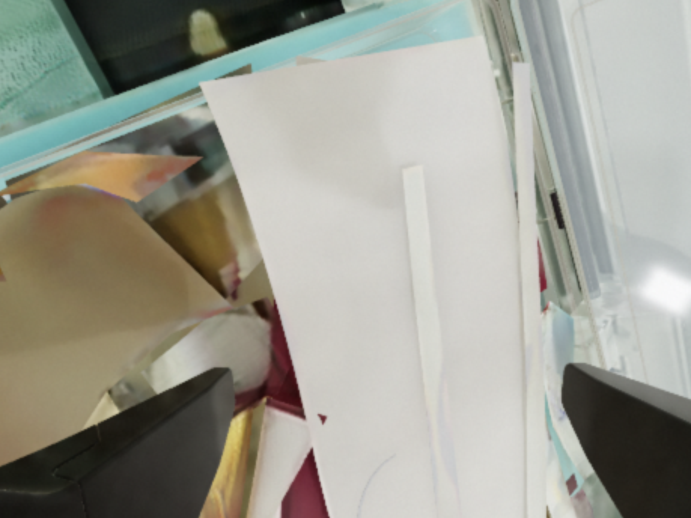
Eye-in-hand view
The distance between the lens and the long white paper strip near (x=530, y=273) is 18.6 cm.
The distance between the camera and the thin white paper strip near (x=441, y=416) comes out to 17.0 cm.
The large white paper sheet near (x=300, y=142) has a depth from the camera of 13.5 cm.
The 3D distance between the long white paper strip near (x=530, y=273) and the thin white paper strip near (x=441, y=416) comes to 6.8 cm.
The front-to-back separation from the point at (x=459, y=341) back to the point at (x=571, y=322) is 3.8 cm.
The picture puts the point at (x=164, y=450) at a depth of 7.4 cm.
